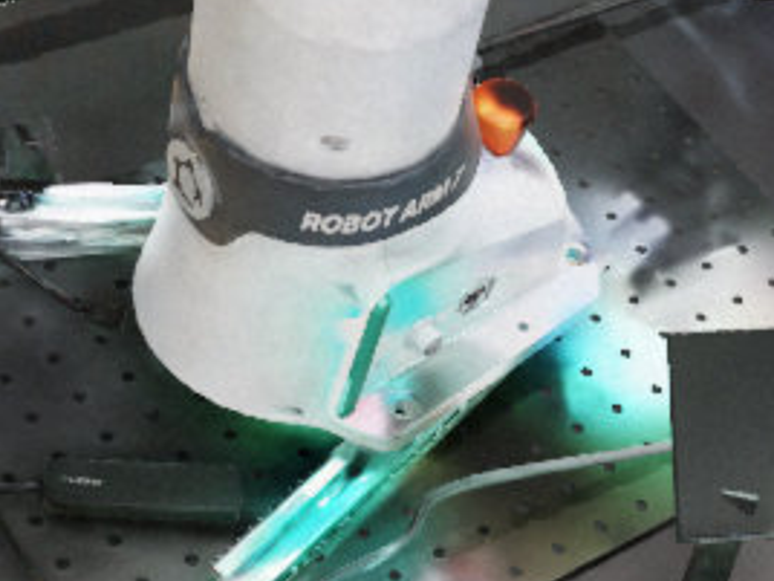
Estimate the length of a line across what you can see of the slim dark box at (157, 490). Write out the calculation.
Actual size ~ 8.6 cm
Endpoints: (46, 485), (239, 494)
Size in pixels = sqrt((239 - 46)**2 + (494 - 485)**2) = 193 px
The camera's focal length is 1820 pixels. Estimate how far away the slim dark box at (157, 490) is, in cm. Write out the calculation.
Depth = focal length * actual size / size in pixels = 1820 * 8.6 / 193 = 81.1 cm
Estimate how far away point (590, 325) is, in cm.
92.4
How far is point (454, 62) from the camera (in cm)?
68.4
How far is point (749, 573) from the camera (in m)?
0.870
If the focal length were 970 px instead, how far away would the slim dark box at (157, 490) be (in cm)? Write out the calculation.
Depth = focal length * actual size / size in pixels = 970 * 8.6 / 193 = 43.2 cm
